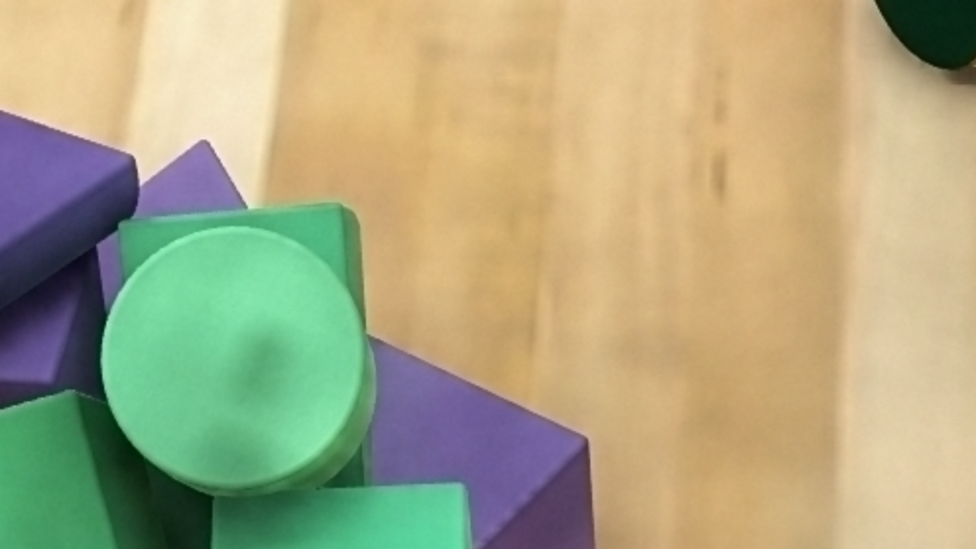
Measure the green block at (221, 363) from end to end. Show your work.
True span ≈ 3.8 cm
Endpoints: (102, 377), (369, 346)
Apparent span = √((369 − 102)² + (377 − 346)²) = 269 px
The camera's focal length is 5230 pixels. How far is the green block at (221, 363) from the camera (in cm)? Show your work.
Depth = focal length × true span / apparent span = 5230 × 3.8 / 269 = 73.9 cm
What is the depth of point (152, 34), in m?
0.99
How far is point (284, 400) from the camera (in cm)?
74.2
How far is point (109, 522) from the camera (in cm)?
75.5
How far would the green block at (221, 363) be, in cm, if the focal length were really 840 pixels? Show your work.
Depth = focal length × true span / apparent span = 840 × 3.8 / 269 = 11.9 cm
